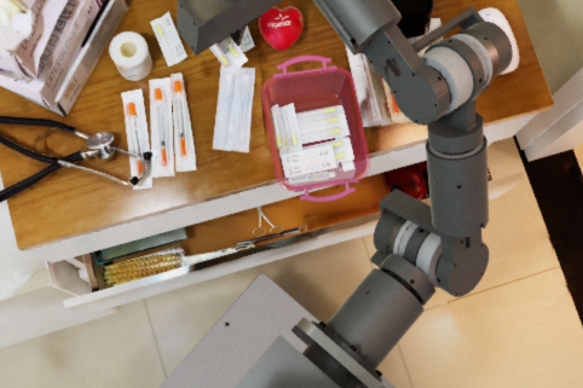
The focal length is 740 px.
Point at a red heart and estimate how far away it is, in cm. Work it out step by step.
Location: (277, 32)
Opposite edges: (266, 40), (297, 9)
Apparent span = √((297 − 266)² + (40 − 9)²) = 44 px
Real span ≈ 7.0 cm
Distance from the camera = focal length × real span ÷ apparent span = 740 × 7.0 ÷ 44 = 117.7 cm
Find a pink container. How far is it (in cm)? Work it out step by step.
Location: (340, 92)
Opposite edges: (300, 55), (329, 200)
Apparent span = √((329 − 300)² + (200 − 55)²) = 148 px
Real span ≈ 22.6 cm
Distance from the camera = focal length × real span ÷ apparent span = 740 × 22.6 ÷ 148 = 113.0 cm
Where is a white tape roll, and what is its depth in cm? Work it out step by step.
Location: (126, 56)
Opposite edges: (120, 32), (142, 78)
Apparent span = √((142 − 120)² + (78 − 32)²) = 51 px
Real span ≈ 7.8 cm
Distance from the camera = focal length × real span ÷ apparent span = 740 × 7.8 ÷ 51 = 113.2 cm
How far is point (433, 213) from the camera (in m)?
0.955
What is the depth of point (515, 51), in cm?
121.7
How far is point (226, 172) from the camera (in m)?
1.175
